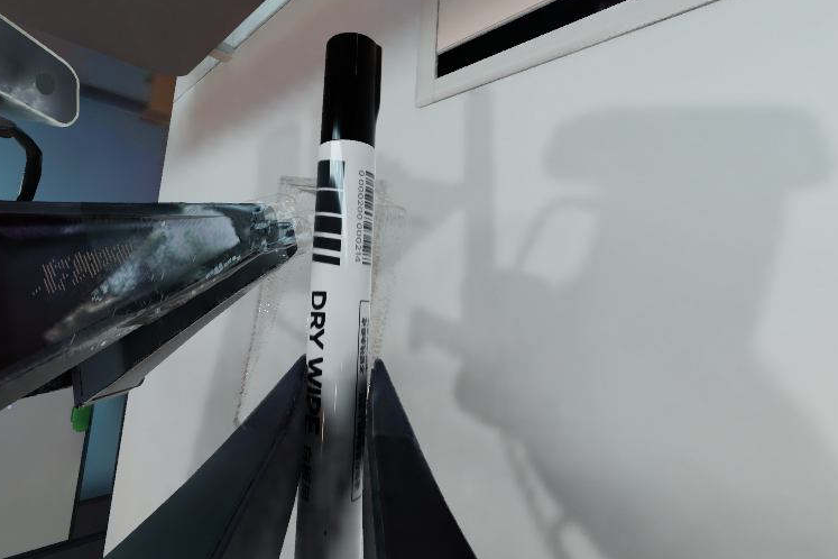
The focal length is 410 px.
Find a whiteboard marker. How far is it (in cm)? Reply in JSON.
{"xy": [347, 290], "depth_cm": 9.8}
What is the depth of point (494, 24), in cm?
20.3
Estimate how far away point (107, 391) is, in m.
0.125
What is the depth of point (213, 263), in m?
0.091
